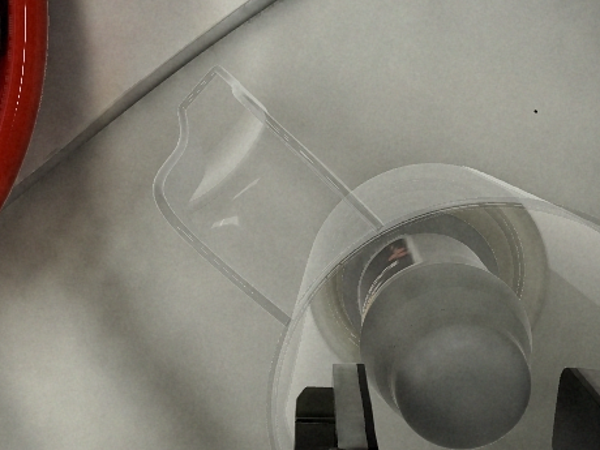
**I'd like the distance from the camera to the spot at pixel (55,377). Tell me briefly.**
Approximately 24.1 cm.

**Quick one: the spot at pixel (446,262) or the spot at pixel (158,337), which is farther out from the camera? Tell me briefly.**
The spot at pixel (158,337) is the more distant one.

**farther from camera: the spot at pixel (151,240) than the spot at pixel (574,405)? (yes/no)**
Yes

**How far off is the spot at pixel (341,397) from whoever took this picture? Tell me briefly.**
That's 14.4 cm.

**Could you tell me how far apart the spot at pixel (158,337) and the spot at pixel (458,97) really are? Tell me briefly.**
About 11.0 cm, straight-line.

